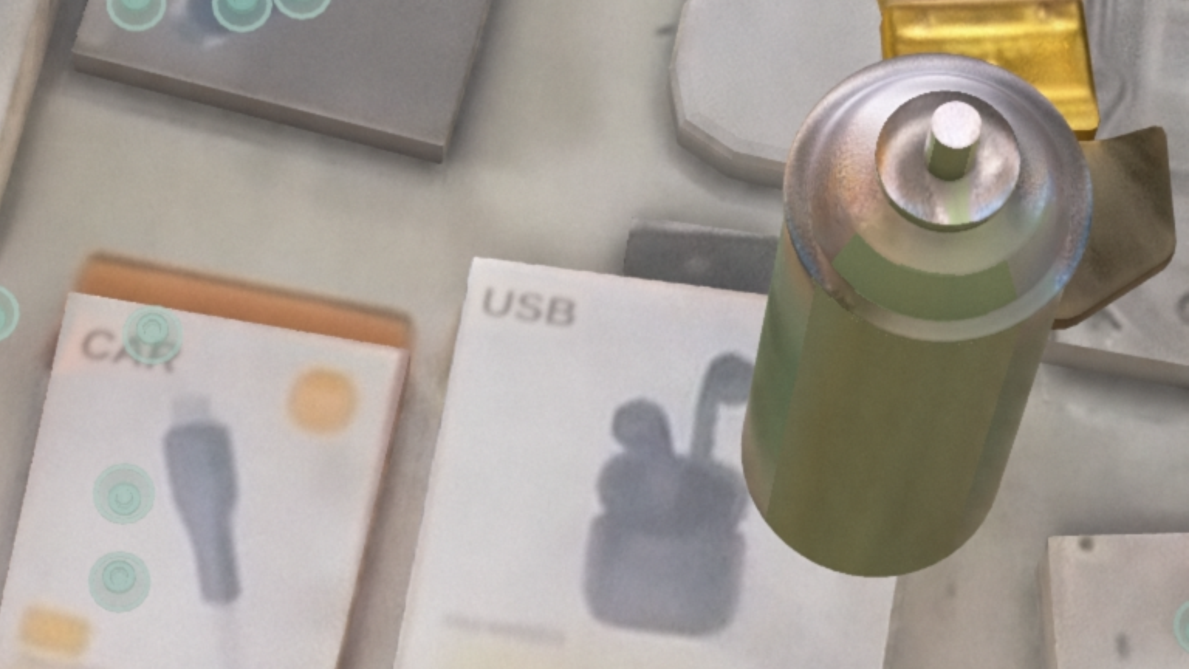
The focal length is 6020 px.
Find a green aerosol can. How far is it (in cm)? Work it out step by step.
Pixel: (959, 276)
Edges: (774, 267), (1040, 362)
Span in pixels = √((1040 − 774)² + (362 − 267)²) = 282 px
True span ≈ 5.9 cm
Depth = focal length × true span ÷ span in pixels = 6020 × 5.9 ÷ 282 = 126.0 cm
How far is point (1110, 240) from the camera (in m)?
1.367
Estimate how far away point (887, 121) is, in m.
1.187
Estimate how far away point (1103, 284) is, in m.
1.363
